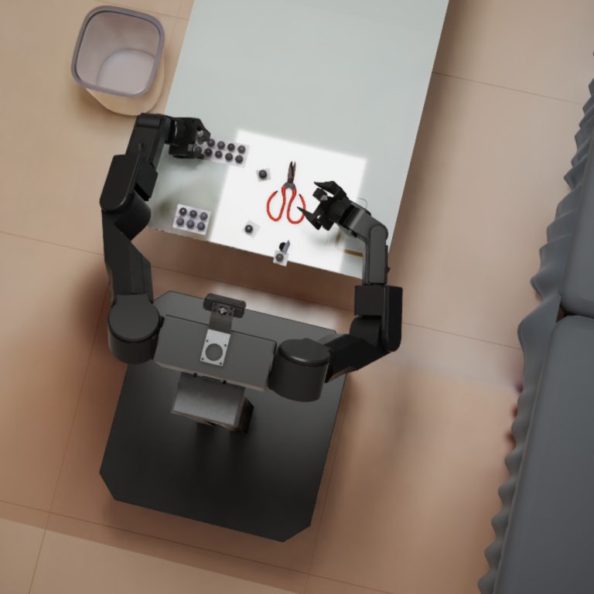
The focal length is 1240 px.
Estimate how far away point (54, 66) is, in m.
3.891
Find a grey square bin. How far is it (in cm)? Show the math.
Position in the image: (121, 56)
Endpoints: (73, 48), (163, 71)
Span in pixels = √((163 - 73)² + (71 - 48)²) = 93 px
Physical span ≈ 28.4 cm
Depth = focal length × physical span / span in pixels = 1240 × 28.4 / 93 = 378.7 cm
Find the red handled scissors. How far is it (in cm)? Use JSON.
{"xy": [291, 175], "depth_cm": 338.3}
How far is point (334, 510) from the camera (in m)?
3.667
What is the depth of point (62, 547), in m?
3.667
